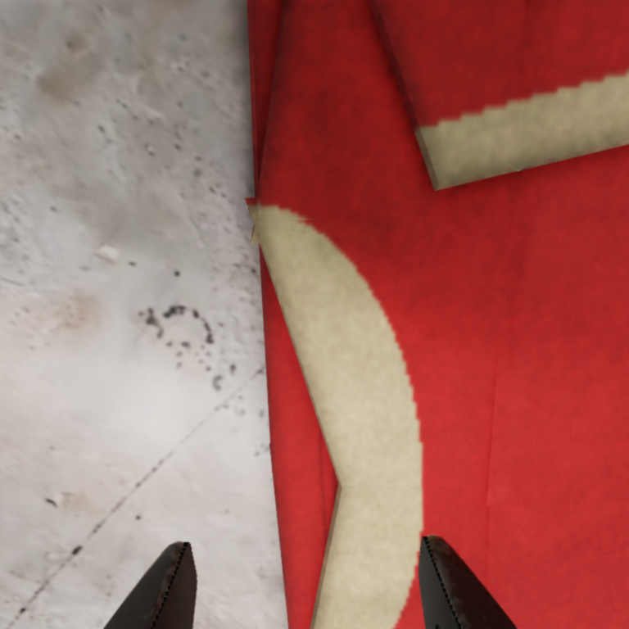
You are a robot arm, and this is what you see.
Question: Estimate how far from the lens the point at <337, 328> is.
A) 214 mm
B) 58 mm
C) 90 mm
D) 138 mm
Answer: D

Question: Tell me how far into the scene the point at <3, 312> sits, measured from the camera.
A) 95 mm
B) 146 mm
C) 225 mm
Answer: B

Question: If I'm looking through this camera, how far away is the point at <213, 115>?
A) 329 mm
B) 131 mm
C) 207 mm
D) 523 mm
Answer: B

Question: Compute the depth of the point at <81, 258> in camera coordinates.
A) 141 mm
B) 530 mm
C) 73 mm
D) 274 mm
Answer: A

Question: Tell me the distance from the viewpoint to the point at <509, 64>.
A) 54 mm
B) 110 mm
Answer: B

